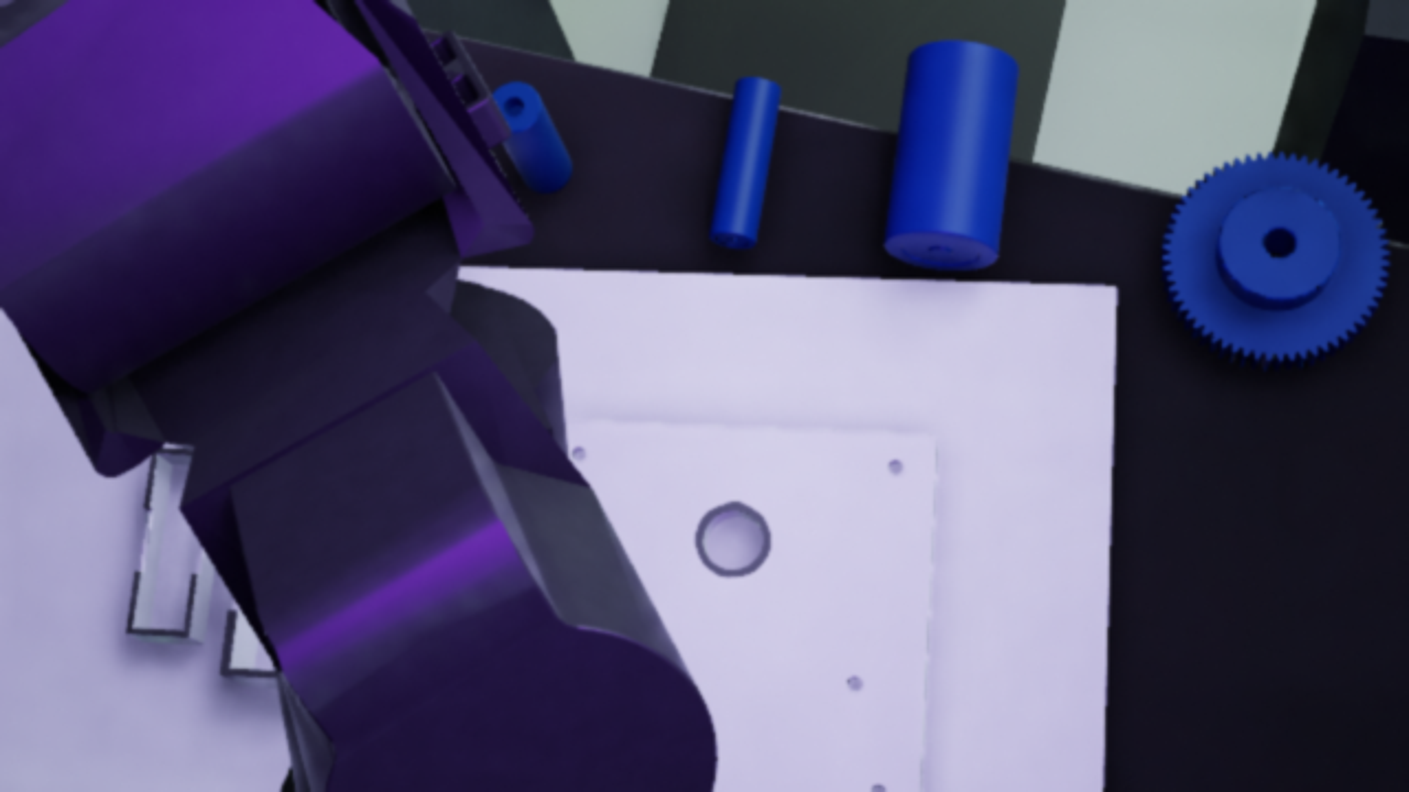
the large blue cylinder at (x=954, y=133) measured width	3.2 cm
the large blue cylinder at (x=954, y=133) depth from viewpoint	64.1 cm
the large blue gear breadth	6.2 cm
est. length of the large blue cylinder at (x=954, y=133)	6.6 cm
